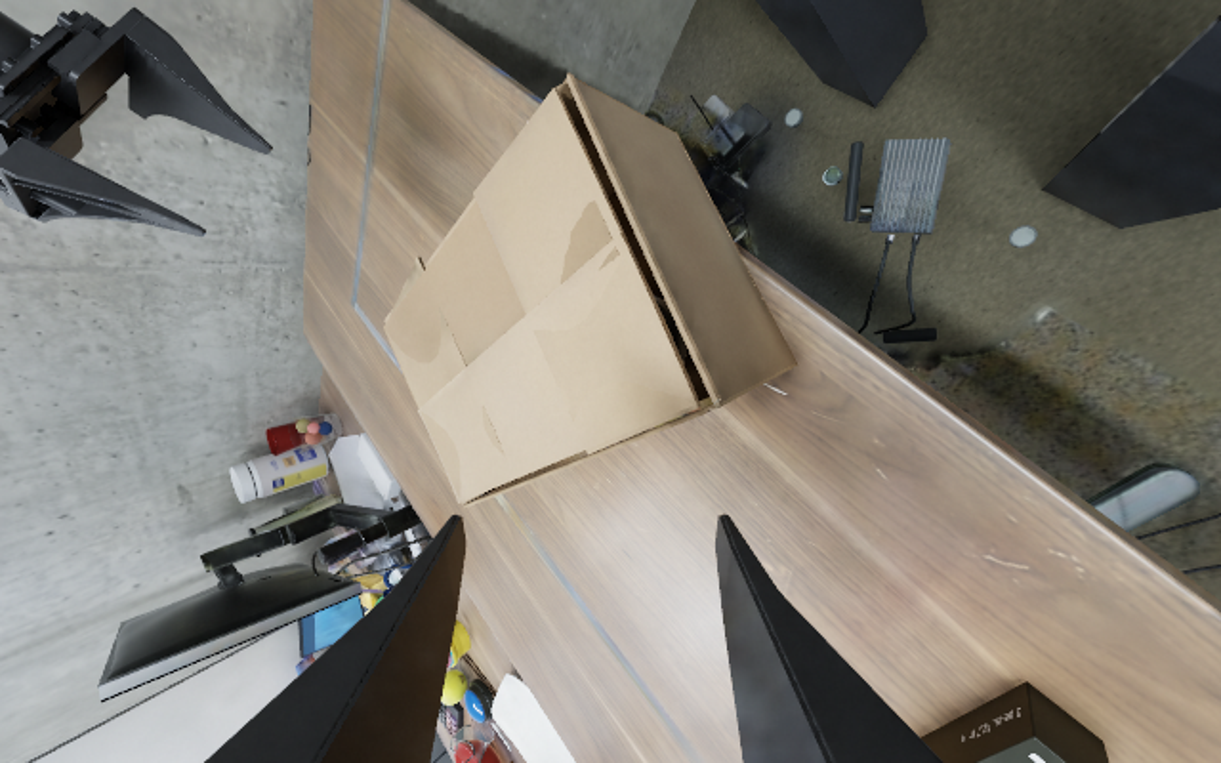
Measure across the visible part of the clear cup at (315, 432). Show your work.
Real size ~ 13.3 cm
Opposite edges: (290, 436), (341, 428)
Apparent size = sqrt((341 - 290)**2 + (436 - 428)**2) = 52 px
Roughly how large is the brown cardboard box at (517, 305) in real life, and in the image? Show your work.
Real size ~ 32.5 cm
Opposite edges: (400, 367), (714, 204)
Apparent size = sqrt((714 - 400)**2 + (367 - 204)**2) = 354 px
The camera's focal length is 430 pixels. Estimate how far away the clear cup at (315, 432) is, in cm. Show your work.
Depth = focal length * real size / apparent size = 430 * 13.3 / 52 = 110.0 cm
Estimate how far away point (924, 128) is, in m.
0.908
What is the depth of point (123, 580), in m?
1.206
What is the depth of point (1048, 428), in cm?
88.6
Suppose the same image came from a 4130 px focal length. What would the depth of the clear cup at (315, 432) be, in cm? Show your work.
Depth = focal length * real size / apparent size = 4130 * 13.3 / 52 = 1056.3 cm
